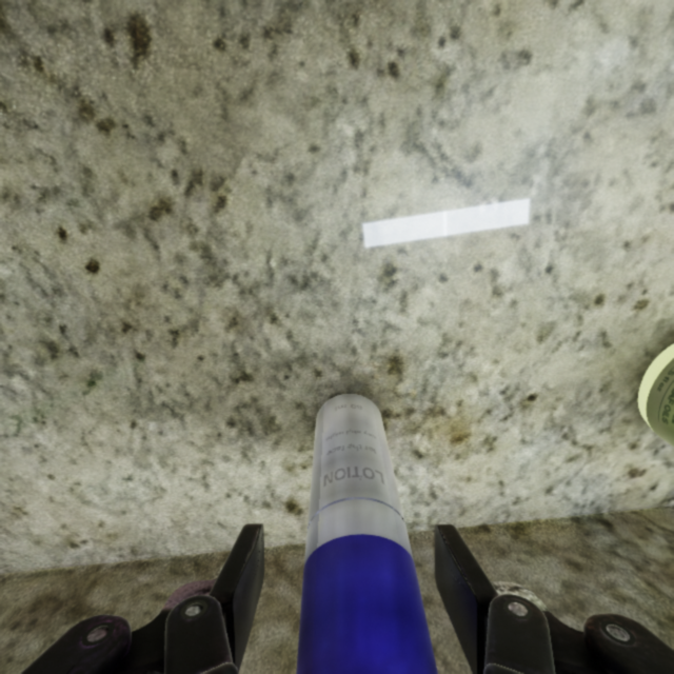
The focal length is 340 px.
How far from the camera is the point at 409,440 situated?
192 millimetres

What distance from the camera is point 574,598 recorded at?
0.570 feet

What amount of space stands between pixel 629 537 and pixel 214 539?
255mm

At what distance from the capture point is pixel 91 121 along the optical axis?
0.133 meters

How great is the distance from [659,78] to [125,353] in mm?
258

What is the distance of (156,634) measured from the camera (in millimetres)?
79

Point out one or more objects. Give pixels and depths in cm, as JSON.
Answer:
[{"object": "lotion bottle", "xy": [361, 491], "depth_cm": 11.8}]

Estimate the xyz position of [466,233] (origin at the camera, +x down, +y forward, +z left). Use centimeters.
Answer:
(-4.6, 14.9, -5.7)

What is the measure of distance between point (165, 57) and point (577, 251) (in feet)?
0.612

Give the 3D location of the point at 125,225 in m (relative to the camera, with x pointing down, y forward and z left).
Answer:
(-0.049, 0.148, 0.093)

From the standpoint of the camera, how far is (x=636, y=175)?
140mm

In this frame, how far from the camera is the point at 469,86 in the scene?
129 mm

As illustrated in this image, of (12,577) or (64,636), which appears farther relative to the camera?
(12,577)

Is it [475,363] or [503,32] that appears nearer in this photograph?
[503,32]

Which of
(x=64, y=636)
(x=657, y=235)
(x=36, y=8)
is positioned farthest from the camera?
(x=657, y=235)

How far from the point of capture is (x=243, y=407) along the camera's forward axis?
18.4 cm

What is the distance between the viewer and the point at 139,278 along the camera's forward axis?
6.19 inches

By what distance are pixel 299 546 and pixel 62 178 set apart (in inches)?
9.42
